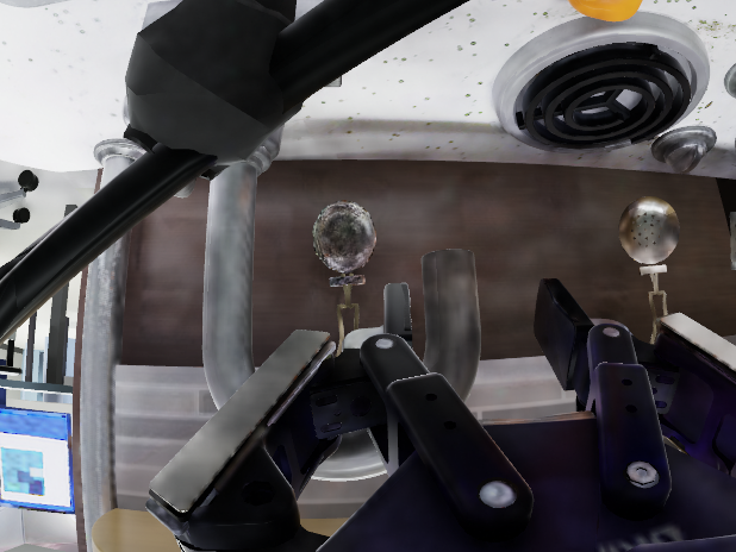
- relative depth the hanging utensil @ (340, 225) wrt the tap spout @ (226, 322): 10.6 centimeters
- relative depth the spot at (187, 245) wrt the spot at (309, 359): 21.7 centimeters
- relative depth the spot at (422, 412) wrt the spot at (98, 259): -19.7 centimeters
